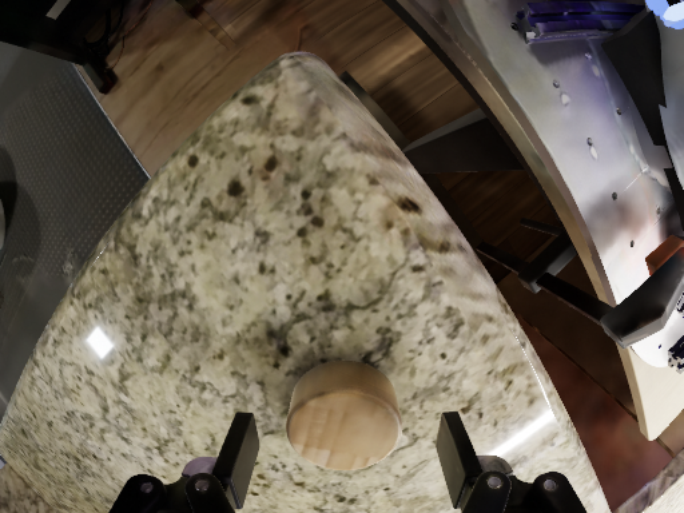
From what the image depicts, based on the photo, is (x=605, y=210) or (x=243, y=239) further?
(x=605, y=210)

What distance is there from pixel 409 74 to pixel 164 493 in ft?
3.671

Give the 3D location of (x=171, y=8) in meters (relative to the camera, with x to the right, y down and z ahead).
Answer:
(-0.617, -0.897, 0.871)

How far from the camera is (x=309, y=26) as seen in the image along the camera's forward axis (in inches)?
35.66

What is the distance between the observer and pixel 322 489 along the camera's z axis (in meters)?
0.164

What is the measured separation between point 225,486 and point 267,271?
0.084 m

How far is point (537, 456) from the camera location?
0.530 ft

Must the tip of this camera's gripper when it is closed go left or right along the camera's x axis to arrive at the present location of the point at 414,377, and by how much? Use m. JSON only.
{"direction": "right", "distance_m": 0.032}

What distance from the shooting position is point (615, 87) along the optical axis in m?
0.149

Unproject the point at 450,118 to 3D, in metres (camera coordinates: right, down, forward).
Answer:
(0.349, -0.443, 0.975)

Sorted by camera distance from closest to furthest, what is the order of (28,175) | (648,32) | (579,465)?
(648,32) < (579,465) < (28,175)

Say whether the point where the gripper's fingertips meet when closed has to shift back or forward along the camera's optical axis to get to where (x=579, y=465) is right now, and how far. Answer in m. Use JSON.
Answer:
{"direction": "forward", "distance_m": 0.030}

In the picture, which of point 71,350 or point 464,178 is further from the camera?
point 464,178

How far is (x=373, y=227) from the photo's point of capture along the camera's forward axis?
0.130m

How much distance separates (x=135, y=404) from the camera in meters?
0.152

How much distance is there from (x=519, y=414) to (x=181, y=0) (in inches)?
35.98

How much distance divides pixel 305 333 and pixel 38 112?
166.2 centimetres

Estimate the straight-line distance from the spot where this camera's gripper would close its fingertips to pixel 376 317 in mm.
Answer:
48

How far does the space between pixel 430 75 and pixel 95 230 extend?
1333mm

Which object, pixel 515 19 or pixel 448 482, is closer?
pixel 448 482

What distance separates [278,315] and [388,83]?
3.304 ft

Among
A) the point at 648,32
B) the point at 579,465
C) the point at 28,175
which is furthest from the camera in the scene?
the point at 28,175

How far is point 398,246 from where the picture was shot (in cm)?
13.2

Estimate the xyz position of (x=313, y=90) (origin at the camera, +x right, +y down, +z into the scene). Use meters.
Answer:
(-0.011, -0.064, 0.118)

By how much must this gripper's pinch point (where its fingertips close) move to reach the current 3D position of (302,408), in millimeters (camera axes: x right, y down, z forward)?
(-18, -12, -14)

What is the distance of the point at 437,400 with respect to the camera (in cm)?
14.9

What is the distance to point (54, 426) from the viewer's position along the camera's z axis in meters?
0.162
